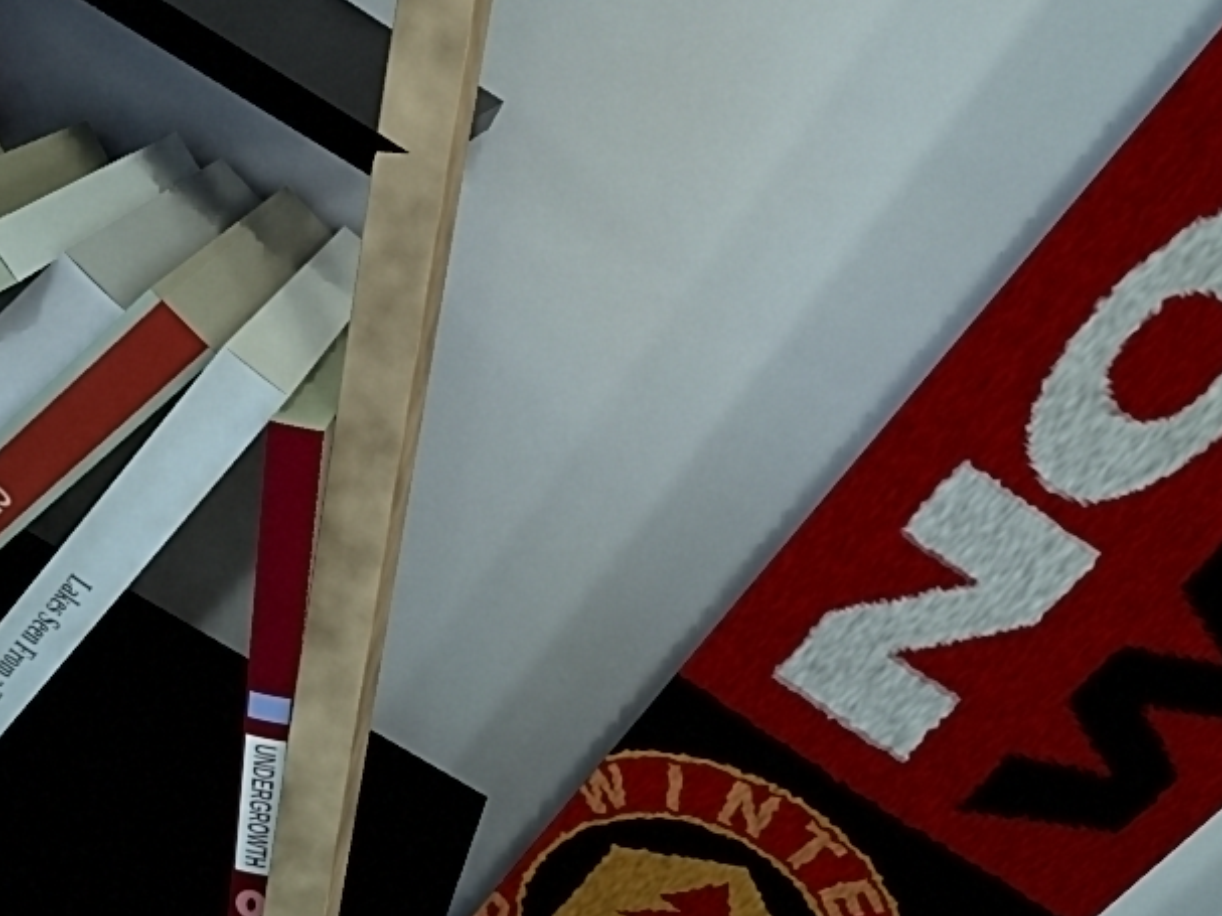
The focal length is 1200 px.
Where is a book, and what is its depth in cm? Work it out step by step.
Position in the image: (147, 339)
Edge pixels: (28, 400), (90, 468)
Size in the image = √((90 - 28)² + (468 - 400)²) = 92 px
Actual size ≈ 2.7 cm
Depth = focal length · actual size / size in the image = 1200 · 2.7 / 92 = 35.2 cm
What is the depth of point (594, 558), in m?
0.514
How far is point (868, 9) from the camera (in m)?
0.424
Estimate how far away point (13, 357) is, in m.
0.362
